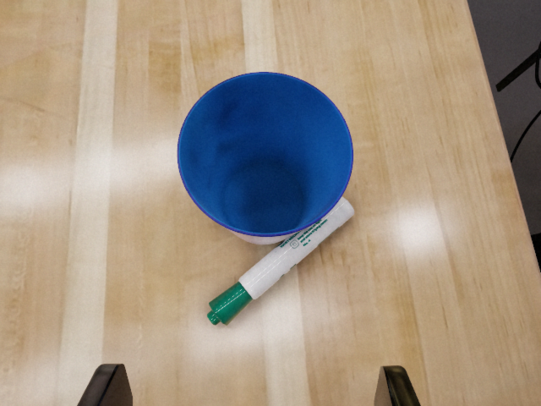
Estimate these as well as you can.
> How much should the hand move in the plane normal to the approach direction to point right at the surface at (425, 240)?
right 0.120 m, down 0.028 m
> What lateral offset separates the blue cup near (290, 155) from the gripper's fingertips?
right 0.020 m
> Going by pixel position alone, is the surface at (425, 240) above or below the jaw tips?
above
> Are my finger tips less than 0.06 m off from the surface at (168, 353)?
no
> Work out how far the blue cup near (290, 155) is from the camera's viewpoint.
0.232 m
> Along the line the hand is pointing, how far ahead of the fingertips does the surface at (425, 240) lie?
0.126 m
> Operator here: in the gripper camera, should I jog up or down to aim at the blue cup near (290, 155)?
up
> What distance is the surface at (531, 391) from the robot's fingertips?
0.218 m
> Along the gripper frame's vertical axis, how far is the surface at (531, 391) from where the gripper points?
down 0.106 m
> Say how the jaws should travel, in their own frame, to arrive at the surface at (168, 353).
left 0.060 m, down 0.081 m, forward 0.072 m
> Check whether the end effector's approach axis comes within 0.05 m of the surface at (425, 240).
no
